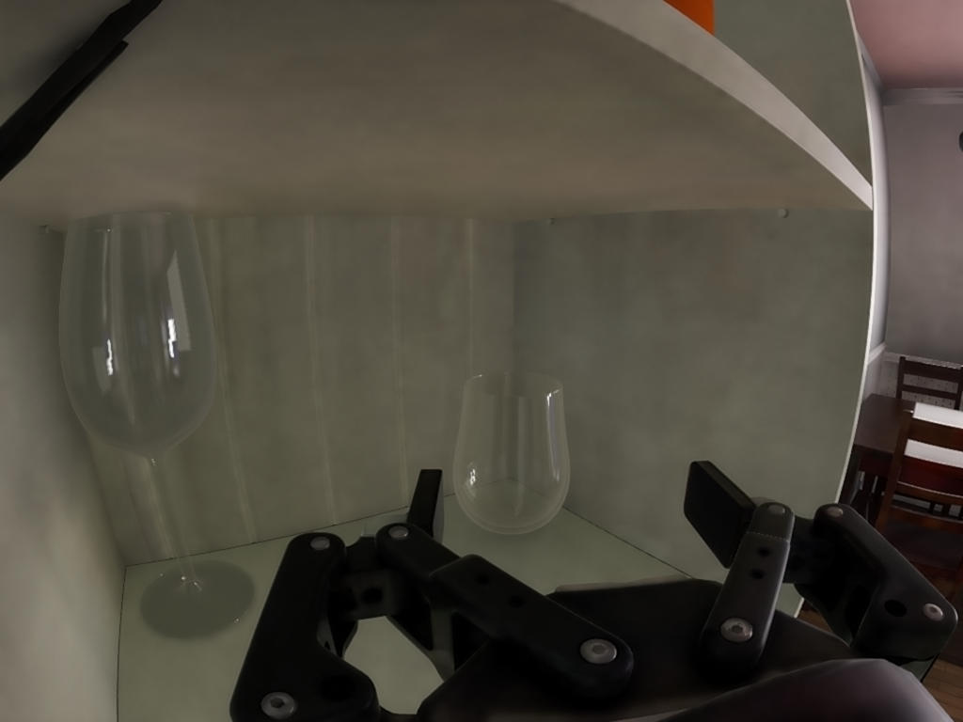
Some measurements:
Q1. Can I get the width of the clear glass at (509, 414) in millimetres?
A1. 82 mm

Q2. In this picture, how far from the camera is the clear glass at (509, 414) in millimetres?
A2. 308 mm

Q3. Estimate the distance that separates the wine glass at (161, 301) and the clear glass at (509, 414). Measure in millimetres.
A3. 217 mm

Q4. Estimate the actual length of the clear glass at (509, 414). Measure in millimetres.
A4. 126 mm

